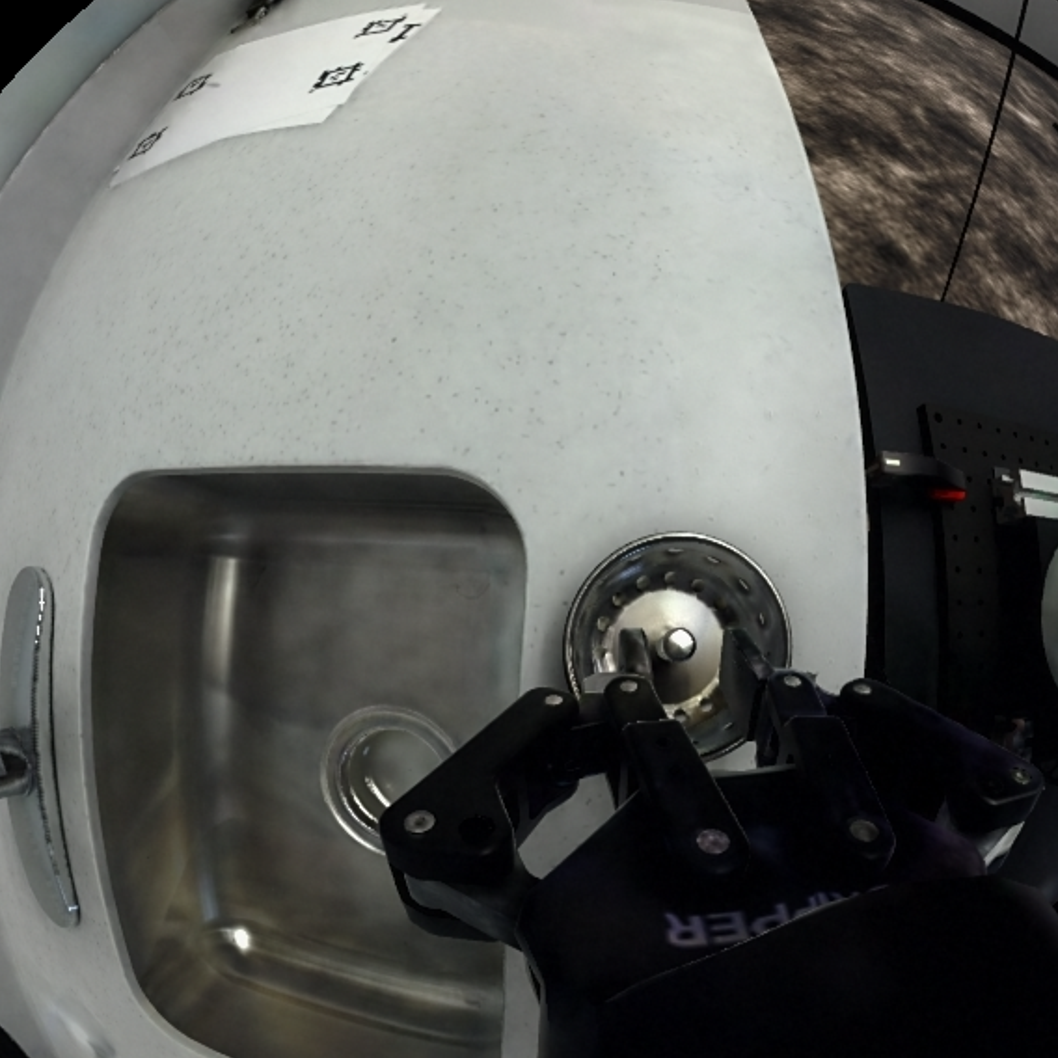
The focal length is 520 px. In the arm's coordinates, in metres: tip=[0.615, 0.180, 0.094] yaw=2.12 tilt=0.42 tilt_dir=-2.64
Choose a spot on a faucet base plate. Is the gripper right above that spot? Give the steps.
Faucet base plate: at (21, 623)
Going straight down, the gripper lands at: (676, 652)
Offset right in the picture: about -0.382 m
Offset up in the picture: about -0.001 m
Picture right, in the arm's axes = (cos(yaw), sin(yaw)) = (cos(2.12), sin(2.12)) = (-0.522, 0.853)
Picture up, in the arm's axes = (-sin(yaw), cos(yaw)) = (-0.853, -0.522)
Move = offset right * picture right + offset up * picture up = -0.382 * (-0.522, 0.853) + (-0.001) * (-0.853, -0.522) = (0.200, -0.325) m
New position = tip + move = (0.615, 0.180) + (0.200, -0.325) = (0.815, -0.145) m
Distance to move = sqrt(0.200^2 + (-0.325)^2) = 0.382 m
Lined up (within 0.02 m)? 0.382 >= 0.02, so no
